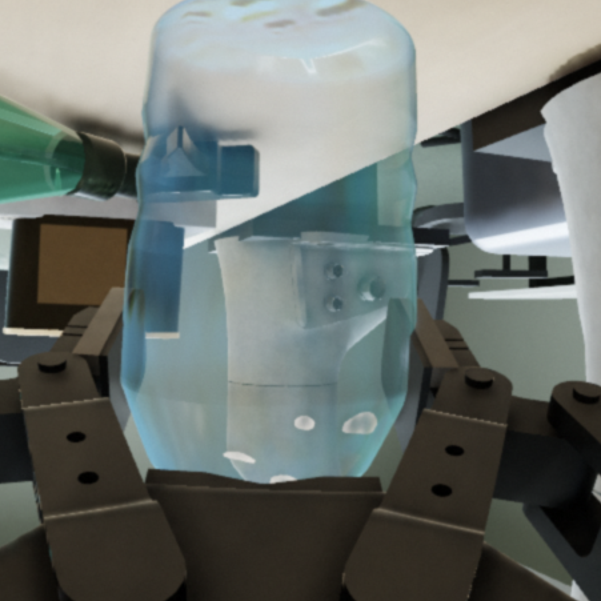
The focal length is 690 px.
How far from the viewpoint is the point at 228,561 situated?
7.3 cm

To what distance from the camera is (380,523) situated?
0.068 meters

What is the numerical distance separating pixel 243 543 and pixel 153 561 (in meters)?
0.017

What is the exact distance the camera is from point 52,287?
34.1cm

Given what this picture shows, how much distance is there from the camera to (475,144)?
286 millimetres

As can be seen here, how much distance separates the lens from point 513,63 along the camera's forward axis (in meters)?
0.219

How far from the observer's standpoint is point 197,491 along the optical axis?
0.084m

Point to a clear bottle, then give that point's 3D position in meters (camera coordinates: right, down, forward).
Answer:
[284, 69], at (-0.003, -0.041, 0.118)

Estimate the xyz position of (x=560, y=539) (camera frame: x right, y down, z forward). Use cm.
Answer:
(4.4, 4.0, 10.5)

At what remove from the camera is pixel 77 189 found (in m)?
0.284

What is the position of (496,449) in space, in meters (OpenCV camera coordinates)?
(0.025, 0.019, 0.085)

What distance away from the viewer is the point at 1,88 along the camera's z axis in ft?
0.783
